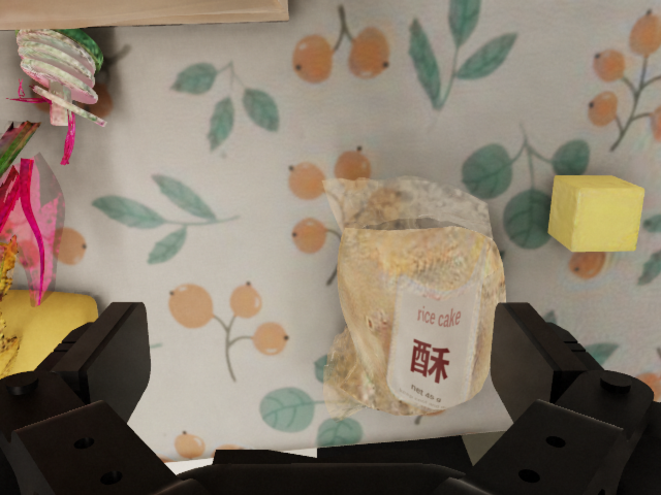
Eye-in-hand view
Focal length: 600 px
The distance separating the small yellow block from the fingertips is 21 cm.
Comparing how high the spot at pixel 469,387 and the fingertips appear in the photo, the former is lower.
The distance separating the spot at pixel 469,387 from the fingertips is 18 cm.
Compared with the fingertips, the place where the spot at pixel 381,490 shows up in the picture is lower.
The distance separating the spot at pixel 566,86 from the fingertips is 23 cm.
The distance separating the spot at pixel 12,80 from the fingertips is 25 cm.
